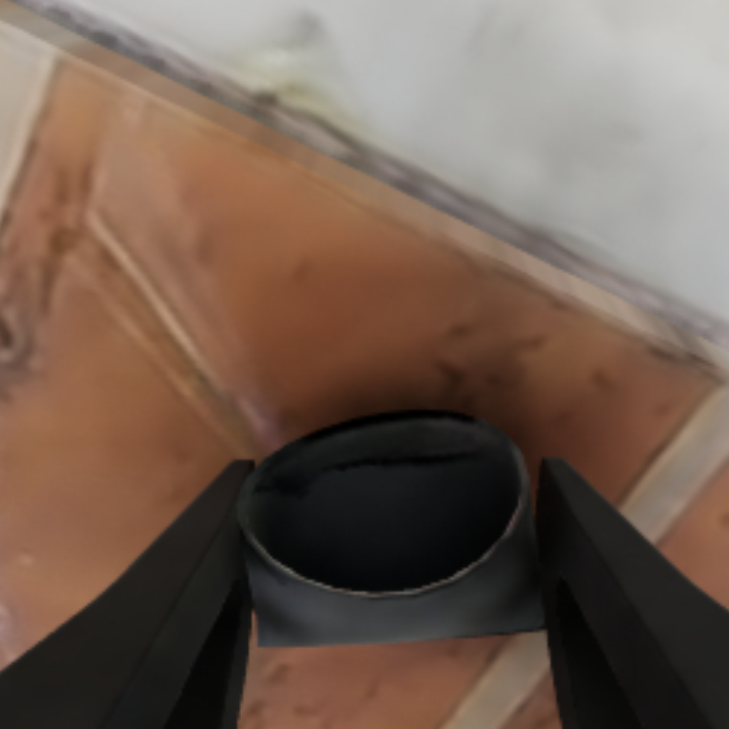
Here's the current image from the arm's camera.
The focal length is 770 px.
Q: So is the dark sleeve located at x=329, y=557 further from the camera than 200mm, would you say?
A: Nope.
Q: Please verify whether the lens is less than 58mm from pixel x=156, y=587.
A: Nope.
Q: Depth estimate for pixel x=209, y=686, please. Report lengths in millimeters.
A: 97
